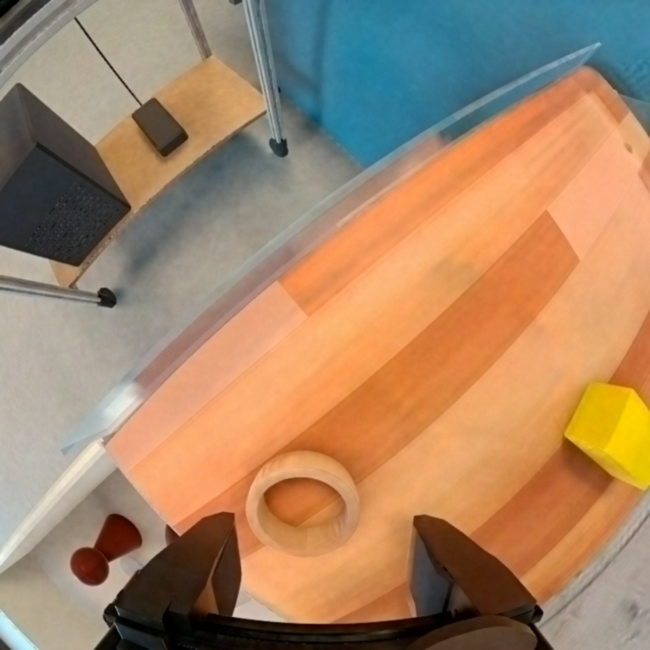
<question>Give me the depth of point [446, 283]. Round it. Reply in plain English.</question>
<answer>Roughly 12 cm.</answer>
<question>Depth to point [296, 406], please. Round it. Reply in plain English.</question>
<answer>About 11 cm.</answer>
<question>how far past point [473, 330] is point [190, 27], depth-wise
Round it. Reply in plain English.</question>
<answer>Looks like 28 cm.</answer>
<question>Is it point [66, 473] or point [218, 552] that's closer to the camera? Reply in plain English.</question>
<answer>It's point [218, 552].</answer>
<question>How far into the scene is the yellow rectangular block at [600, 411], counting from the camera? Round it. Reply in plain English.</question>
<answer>Depth: 10 cm.</answer>
